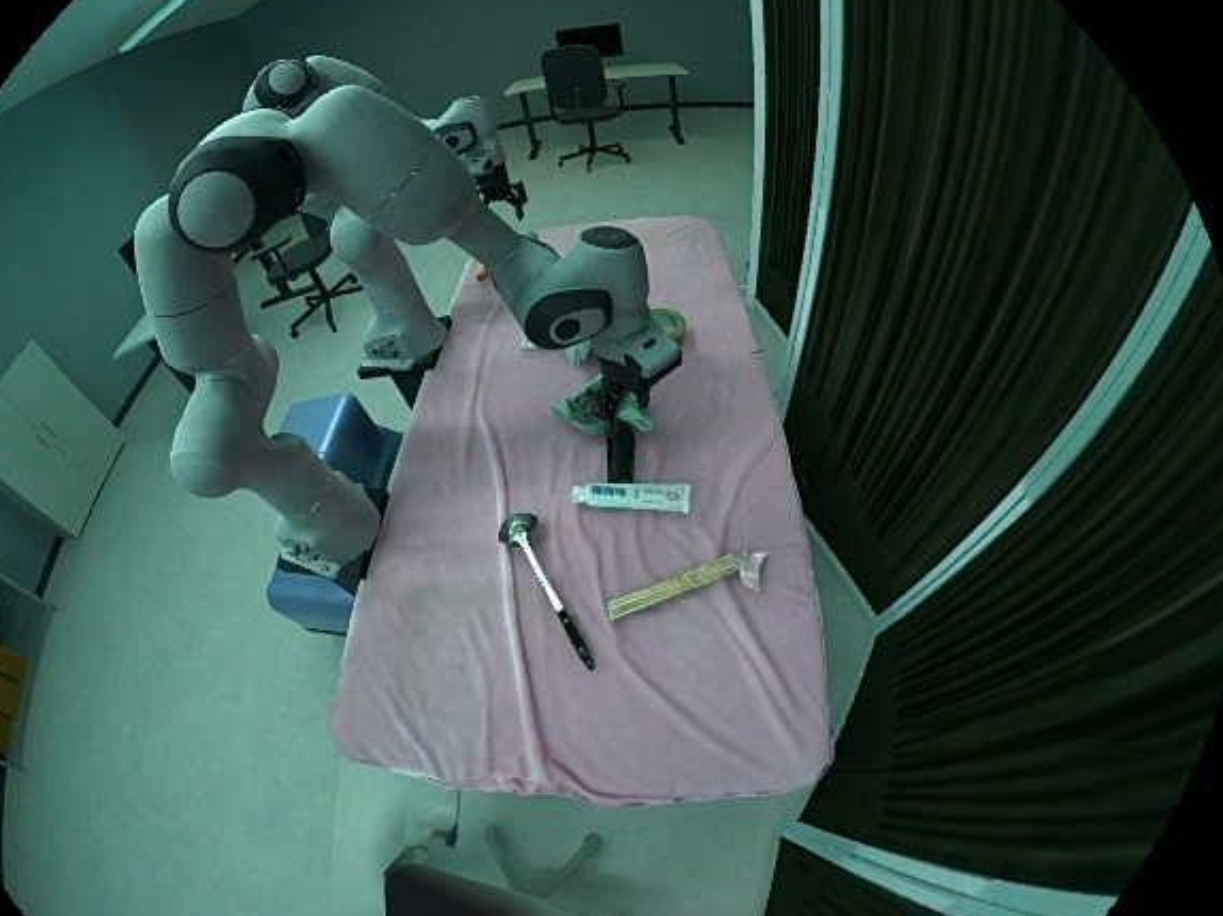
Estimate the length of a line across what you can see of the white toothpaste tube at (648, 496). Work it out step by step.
Physical span ≈ 16.3 cm
Opposite edges: (586, 492), (690, 499)
Span in pixels = √((690 − 586)² + (499 − 492)²) = 104 px
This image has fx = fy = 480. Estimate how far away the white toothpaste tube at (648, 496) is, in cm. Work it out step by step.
Distance = focal length × physical span ÷ span in pixels = 480 × 16.3 ÷ 104 = 75.2 cm
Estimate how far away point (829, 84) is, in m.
0.543
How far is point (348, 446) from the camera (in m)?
0.970
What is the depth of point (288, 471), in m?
0.584
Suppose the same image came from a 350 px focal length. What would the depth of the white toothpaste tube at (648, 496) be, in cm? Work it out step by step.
Distance = focal length × physical span ÷ span in pixels = 350 × 16.3 ÷ 104 = 54.9 cm
